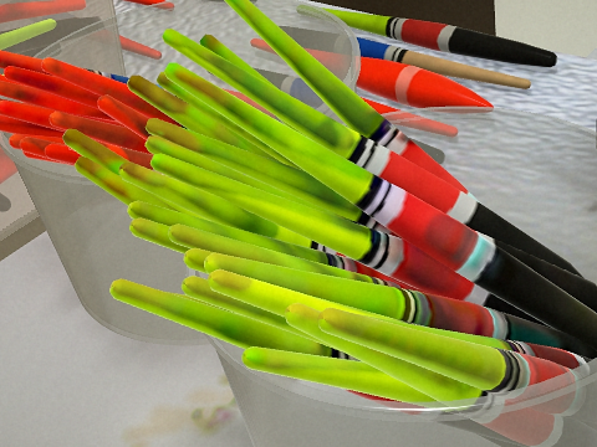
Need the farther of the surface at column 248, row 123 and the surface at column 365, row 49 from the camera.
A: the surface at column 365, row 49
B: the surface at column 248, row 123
A

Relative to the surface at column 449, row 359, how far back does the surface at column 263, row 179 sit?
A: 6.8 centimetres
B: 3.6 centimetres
A

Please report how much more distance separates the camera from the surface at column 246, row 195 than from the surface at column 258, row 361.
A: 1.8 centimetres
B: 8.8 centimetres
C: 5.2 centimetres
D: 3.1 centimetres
C

